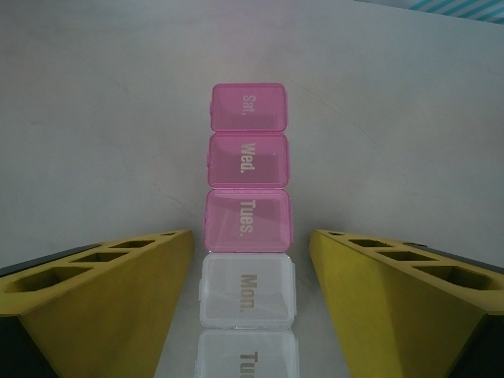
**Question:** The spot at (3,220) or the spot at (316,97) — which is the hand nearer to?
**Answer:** the spot at (316,97)

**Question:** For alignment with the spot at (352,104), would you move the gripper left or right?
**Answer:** right

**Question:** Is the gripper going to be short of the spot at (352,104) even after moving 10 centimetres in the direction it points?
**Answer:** no

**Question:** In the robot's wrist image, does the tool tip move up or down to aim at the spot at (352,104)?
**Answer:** up

